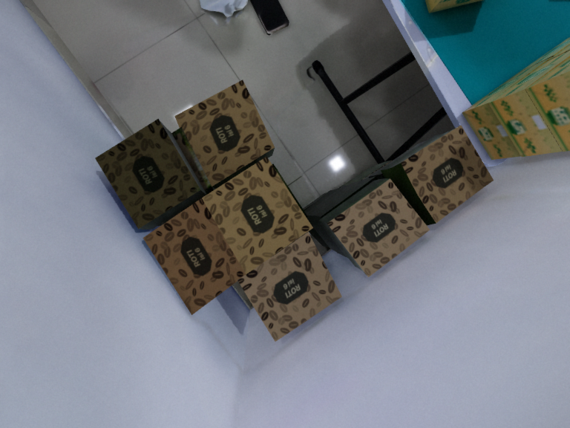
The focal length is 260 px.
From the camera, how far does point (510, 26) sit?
56.2cm

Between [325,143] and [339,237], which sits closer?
[339,237]

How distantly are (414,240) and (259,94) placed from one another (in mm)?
662

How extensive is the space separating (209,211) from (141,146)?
0.148m

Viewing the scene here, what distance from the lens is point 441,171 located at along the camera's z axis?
0.468 meters

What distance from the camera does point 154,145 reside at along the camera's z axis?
42.2 cm

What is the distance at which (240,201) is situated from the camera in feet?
1.432

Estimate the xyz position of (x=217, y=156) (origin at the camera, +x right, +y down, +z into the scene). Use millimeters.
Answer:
(-129, -109, 501)

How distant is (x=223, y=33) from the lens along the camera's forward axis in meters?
0.842

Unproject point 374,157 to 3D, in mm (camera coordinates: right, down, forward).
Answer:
(298, -187, 878)

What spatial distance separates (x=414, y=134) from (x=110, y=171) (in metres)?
0.721

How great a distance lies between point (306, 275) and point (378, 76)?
58.1 centimetres

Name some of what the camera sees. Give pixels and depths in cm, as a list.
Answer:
- yellow box (521, 132): 46.9 cm

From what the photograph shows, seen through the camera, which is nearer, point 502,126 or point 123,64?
point 502,126

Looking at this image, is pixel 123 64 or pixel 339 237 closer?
pixel 339 237

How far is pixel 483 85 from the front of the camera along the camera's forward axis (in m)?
0.559

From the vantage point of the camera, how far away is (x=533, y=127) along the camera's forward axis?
17.59 inches

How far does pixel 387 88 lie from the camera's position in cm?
89.5
